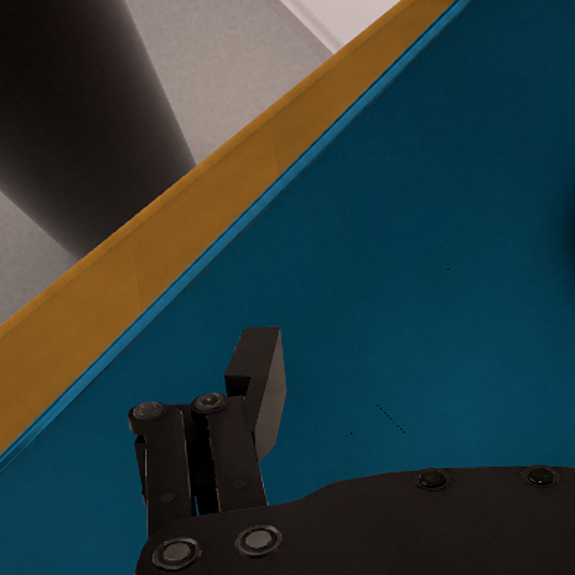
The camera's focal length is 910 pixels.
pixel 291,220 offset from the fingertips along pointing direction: 0.080 m.
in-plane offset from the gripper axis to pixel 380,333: 0.017 m left, 0.026 m down.
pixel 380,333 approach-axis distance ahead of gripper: 0.062 m.
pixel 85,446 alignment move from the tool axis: 0.094 m left, 0.047 m down.
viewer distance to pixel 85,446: 0.238 m.
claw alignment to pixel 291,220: 0.042 m left, 0.001 m up.
